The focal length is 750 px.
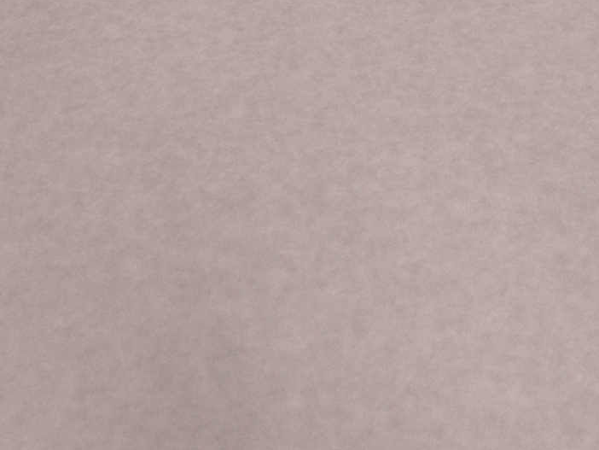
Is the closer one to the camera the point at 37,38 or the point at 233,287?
the point at 233,287

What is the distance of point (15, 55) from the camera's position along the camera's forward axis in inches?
6.75

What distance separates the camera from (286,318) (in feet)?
0.444

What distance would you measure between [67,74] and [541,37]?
10.7 cm

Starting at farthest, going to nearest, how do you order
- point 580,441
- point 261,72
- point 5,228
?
point 261,72 → point 5,228 → point 580,441

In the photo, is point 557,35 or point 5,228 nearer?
point 5,228

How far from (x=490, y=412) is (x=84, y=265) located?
0.078m

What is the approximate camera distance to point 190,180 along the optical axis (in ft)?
0.494

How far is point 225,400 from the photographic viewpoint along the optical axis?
0.128m

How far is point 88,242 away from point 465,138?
78 millimetres

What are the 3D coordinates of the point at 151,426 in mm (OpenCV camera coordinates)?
(-25, 34, 126)

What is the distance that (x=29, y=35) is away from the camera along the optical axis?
6.90 inches

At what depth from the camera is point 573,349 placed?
0.130m

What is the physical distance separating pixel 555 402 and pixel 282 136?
0.241 feet

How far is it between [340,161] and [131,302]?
0.050 metres

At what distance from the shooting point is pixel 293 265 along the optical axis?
0.461 ft

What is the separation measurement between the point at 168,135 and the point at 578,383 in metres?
0.092

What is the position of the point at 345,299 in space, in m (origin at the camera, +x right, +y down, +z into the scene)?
(0.008, 0.014, 0.137)

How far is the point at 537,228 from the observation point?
14.3 centimetres

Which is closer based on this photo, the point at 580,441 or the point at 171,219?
the point at 580,441

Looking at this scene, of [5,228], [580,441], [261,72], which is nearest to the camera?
[580,441]

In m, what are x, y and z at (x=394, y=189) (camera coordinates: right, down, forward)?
(0.019, -0.007, 0.149)

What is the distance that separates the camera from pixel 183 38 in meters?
0.173
